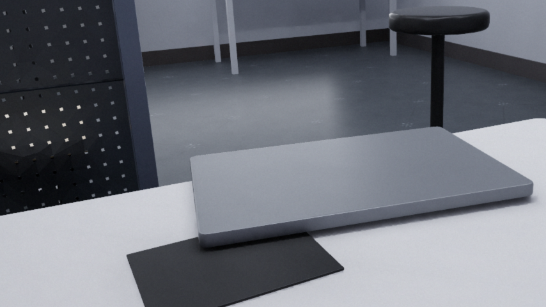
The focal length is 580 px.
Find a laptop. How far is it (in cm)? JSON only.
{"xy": [339, 194], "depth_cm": 64.2}
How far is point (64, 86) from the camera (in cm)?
88.6
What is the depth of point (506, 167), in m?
0.700
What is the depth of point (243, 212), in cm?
60.7
